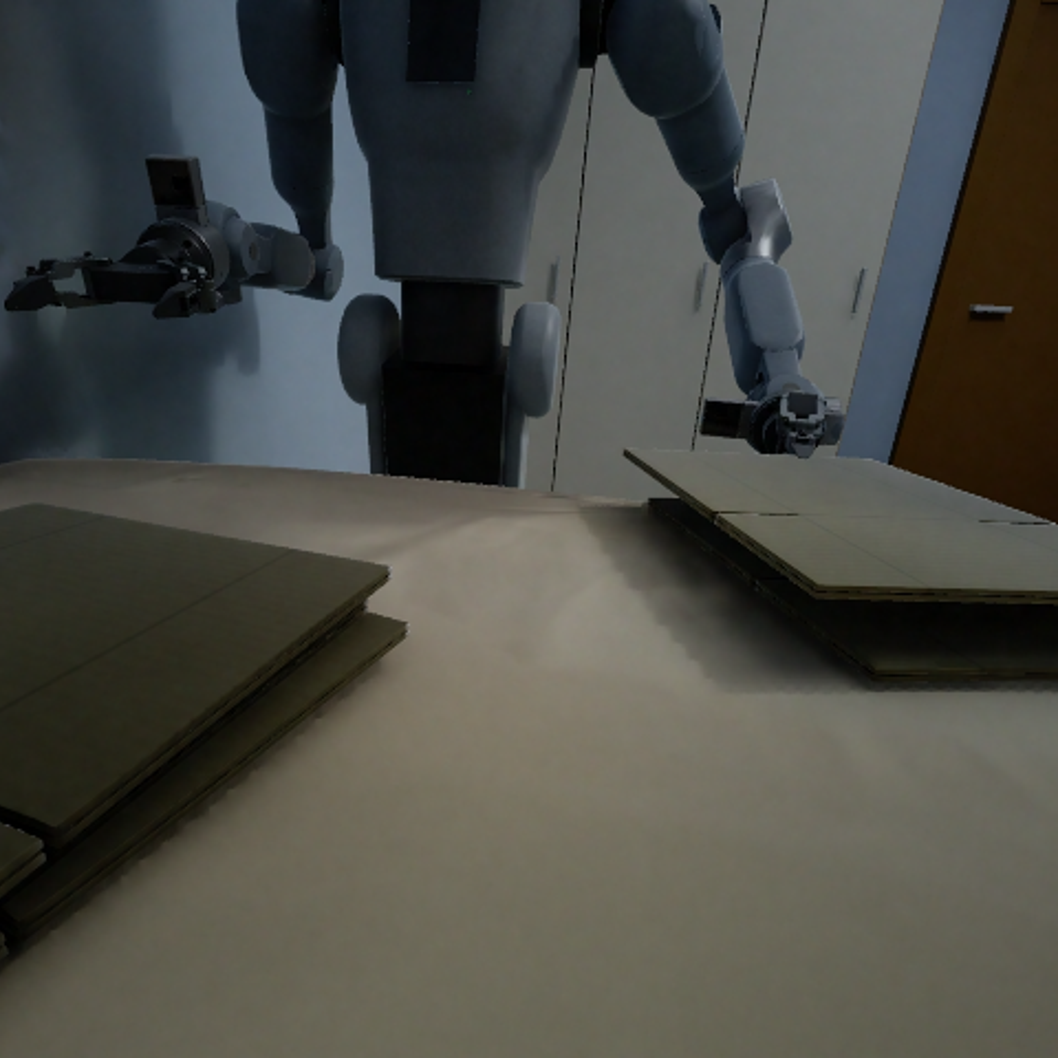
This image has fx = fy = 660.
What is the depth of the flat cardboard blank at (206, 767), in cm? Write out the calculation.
Real size ≈ 16.4 cm
Opposite edges: (2, 927), (397, 619)
Size in pixels = √((397 − 2)² + (927 − 619)²) = 501 px
Depth = focal length × real size / size in pixels = 660 × 16.4 / 501 = 21.6 cm
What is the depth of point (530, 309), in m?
0.790
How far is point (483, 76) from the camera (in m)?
0.655
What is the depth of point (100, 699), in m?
0.184
